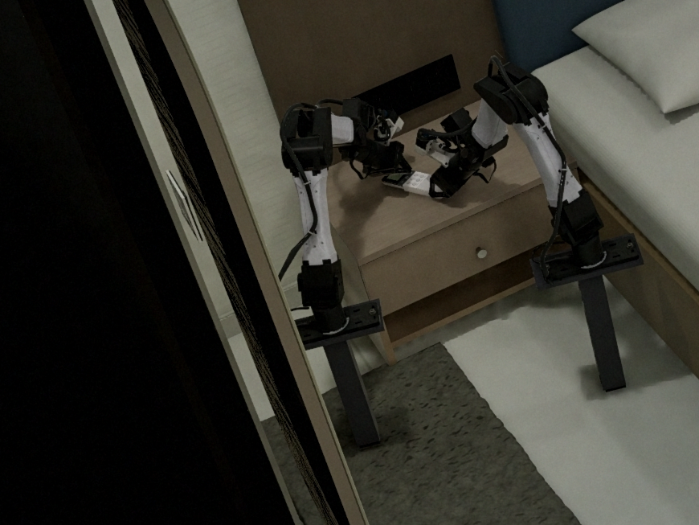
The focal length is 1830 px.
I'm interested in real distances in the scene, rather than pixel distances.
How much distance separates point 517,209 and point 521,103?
1.674 ft

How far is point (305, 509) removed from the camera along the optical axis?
3.916 meters

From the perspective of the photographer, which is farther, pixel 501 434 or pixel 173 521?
pixel 501 434

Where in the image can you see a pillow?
(664,51)

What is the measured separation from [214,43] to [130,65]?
19.5cm

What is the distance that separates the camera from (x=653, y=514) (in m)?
3.677

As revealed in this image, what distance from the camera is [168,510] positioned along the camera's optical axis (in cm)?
283.1

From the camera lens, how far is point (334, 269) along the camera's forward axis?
3.747 m

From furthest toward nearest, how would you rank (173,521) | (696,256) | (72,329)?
1. (696,256)
2. (173,521)
3. (72,329)

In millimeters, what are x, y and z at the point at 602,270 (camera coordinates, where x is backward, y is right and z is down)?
(-3748, 518, 16)

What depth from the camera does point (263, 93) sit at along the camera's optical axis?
163.90 inches

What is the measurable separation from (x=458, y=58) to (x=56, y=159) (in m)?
1.967

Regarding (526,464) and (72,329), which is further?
(526,464)

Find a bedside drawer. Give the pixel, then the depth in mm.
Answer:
[463, 246], 4088 mm

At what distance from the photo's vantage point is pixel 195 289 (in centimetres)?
322.3

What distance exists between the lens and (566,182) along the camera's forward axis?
368.3 cm

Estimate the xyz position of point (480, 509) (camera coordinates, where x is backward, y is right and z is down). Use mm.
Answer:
(-3788, 270, 510)

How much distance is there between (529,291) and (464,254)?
28.2 cm

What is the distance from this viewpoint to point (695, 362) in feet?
12.818
